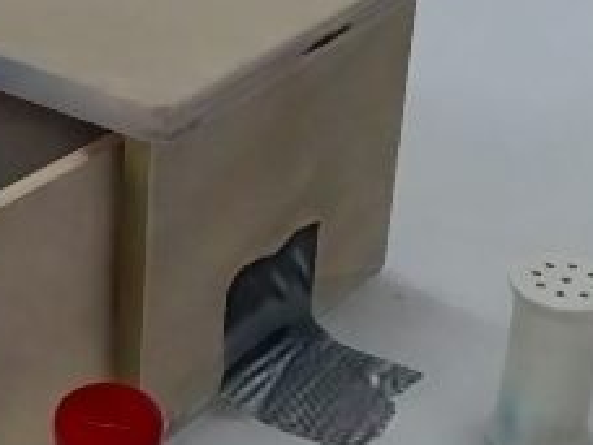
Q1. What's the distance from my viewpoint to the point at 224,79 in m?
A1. 0.436 meters

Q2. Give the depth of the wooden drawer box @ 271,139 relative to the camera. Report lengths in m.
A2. 0.483 meters

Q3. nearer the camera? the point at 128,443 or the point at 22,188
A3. the point at 128,443

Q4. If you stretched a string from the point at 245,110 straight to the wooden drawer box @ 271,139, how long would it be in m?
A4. 0.019 meters

